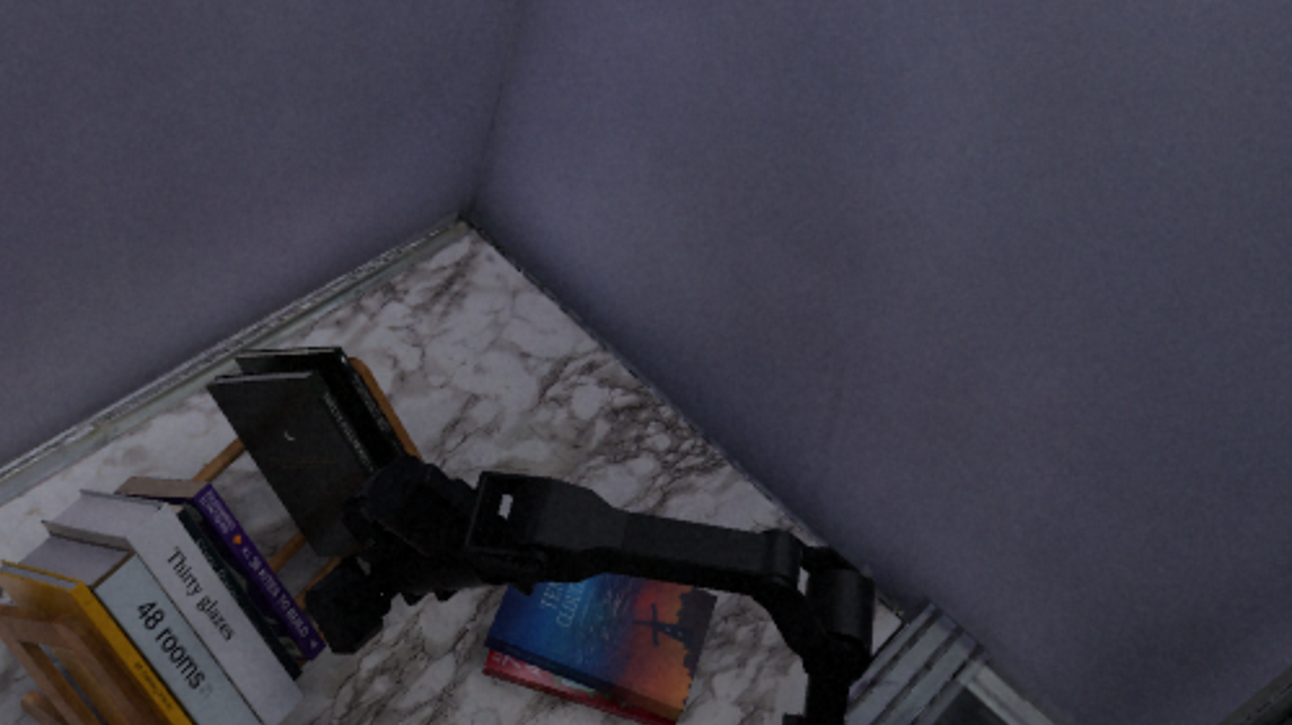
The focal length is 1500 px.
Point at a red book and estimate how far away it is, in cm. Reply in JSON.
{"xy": [529, 679], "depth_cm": 149.8}
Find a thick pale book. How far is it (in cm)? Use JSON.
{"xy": [169, 565], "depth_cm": 120.9}
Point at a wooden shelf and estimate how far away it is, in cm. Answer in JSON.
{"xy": [11, 625], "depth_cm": 123.8}
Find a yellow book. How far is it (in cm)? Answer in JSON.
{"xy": [73, 602], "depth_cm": 116.1}
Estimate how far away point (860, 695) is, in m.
1.620
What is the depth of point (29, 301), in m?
1.373
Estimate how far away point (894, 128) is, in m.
1.425
